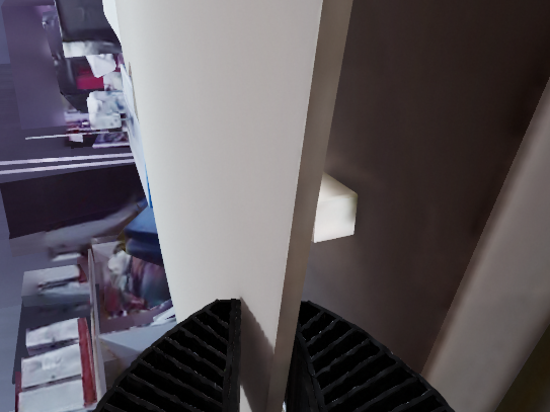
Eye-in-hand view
Input: Say the depth of pixel 281,344. Tell me briefly.
Output: Pixel 281,344 is at a depth of 8.4 centimeters.
Input: Say the depth of pixel 387,252. Tell me briefly.
Output: Pixel 387,252 is at a depth of 16.3 centimeters.
Input: Say the depth of pixel 481,34. Tell me briefly.
Output: Pixel 481,34 is at a depth of 11.5 centimeters.
Input: Say the depth of pixel 250,351. Tell me briefly.
Output: Pixel 250,351 is at a depth of 10.2 centimeters.
